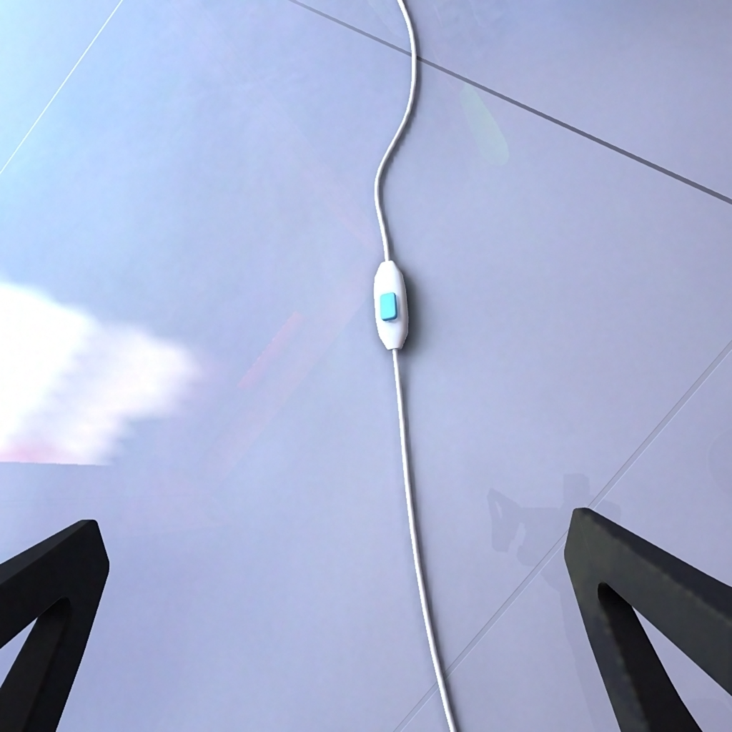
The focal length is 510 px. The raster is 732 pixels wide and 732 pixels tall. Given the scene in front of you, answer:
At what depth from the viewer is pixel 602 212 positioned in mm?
360

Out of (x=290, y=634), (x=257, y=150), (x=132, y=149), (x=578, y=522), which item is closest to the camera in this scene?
(x=578, y=522)

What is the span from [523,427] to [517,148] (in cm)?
21.5

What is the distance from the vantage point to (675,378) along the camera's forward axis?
322mm

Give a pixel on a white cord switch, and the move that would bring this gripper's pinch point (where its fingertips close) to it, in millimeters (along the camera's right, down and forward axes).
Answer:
(392,287), offset (26, -98, 285)

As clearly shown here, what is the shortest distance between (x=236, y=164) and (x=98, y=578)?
1.532 ft

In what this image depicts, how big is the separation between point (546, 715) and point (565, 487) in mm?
136

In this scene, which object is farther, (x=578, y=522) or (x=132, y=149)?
(x=132, y=149)

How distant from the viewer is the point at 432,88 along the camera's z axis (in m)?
0.433

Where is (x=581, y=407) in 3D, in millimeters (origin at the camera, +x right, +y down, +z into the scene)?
(143, 27, 339)

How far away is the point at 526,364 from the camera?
35.8 centimetres

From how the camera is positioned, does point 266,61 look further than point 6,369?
No

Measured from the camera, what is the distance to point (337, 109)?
0.466 meters

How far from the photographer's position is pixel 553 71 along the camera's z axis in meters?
0.396

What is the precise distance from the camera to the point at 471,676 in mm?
330

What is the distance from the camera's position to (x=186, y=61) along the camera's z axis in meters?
0.558

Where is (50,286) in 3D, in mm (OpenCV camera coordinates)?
(-349, -88, 564)

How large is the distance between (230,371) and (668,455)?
33.9 centimetres
